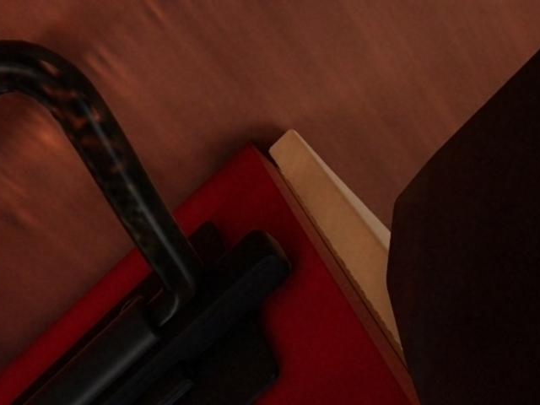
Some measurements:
### In this image, is the point at x=299, y=65 over 200 mm away from the camera? Return a boolean.
False

### At what distance from the camera does the point at x=203, y=258 appear?
147 mm.

### Report the point-to-point distance between the point at x=467, y=19 and the point at x=82, y=374.
115 mm.

